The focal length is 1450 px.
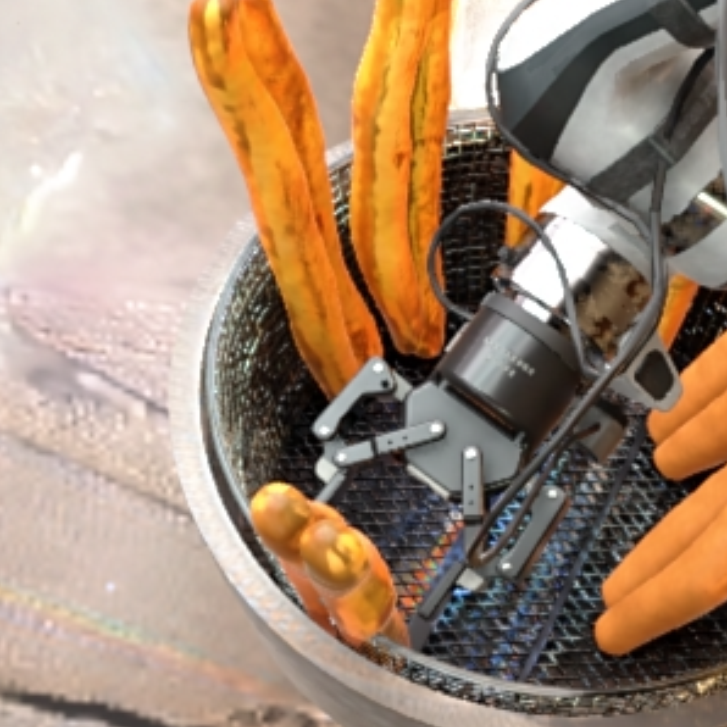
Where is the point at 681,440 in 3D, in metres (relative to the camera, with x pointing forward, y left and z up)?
(1.032, -0.228, -0.055)

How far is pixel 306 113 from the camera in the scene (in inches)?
34.70

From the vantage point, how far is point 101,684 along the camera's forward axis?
1664 millimetres

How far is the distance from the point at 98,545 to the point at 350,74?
2.741 ft

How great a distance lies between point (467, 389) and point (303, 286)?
0.19 meters

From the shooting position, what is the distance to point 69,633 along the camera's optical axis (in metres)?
1.70

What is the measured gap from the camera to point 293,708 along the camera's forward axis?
5.431ft

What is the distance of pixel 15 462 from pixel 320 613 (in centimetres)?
106.6

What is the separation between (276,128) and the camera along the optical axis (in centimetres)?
86.7

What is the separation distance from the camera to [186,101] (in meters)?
2.15

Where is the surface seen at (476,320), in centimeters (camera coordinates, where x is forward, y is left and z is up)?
(81.9, -6.4, 2.4)

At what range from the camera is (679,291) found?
1.03 m

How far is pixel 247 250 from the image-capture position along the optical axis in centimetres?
94.7

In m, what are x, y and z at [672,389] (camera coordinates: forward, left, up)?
(0.840, -0.180, -0.015)

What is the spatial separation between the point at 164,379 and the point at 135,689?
41.9 cm

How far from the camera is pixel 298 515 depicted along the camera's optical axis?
67.6cm
